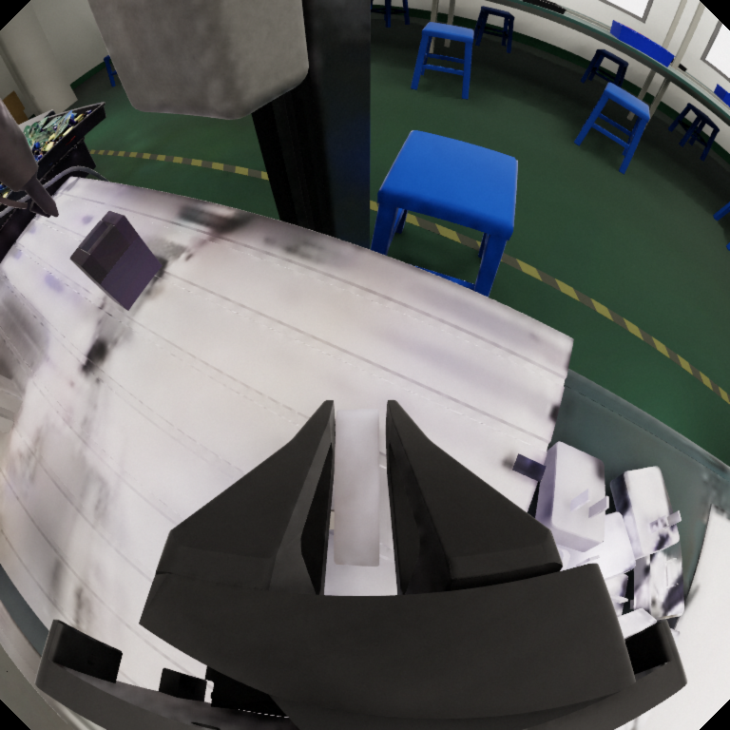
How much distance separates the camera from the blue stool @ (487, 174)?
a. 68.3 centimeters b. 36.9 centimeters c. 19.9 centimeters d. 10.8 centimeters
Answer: a.
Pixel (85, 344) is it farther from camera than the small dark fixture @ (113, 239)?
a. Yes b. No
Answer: a.
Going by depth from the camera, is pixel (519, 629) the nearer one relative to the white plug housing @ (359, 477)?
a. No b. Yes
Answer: b.
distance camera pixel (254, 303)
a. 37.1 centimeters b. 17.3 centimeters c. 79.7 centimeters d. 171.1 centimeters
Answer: b.
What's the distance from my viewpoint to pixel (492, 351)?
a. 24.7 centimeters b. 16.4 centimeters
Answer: b.
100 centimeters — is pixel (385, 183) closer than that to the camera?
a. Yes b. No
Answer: a.
